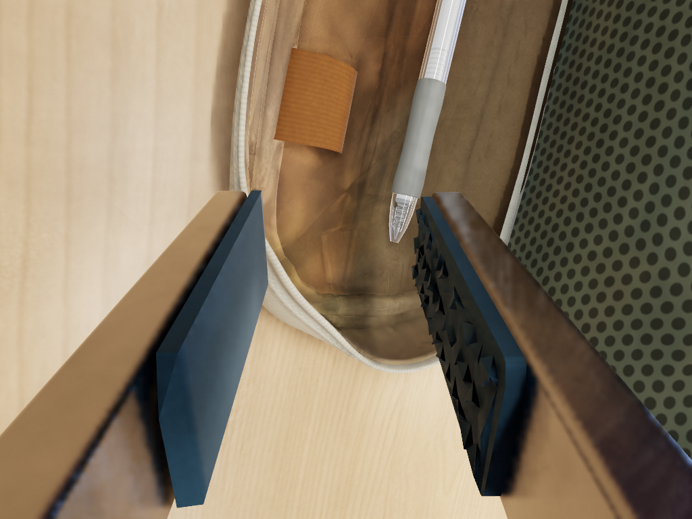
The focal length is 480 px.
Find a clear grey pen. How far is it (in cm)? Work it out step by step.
Pixel: (423, 137)
Edge pixels: (409, 116), (437, 122)
Size in the image = sqrt((437 - 409)**2 + (122 - 116)**2) = 29 px
True size ~ 1.0 cm
Distance = focal length * true size / size in the image = 480 * 1.0 / 29 = 16.6 cm
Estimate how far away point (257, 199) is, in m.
0.086
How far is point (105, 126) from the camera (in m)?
0.120
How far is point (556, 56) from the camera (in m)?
0.180
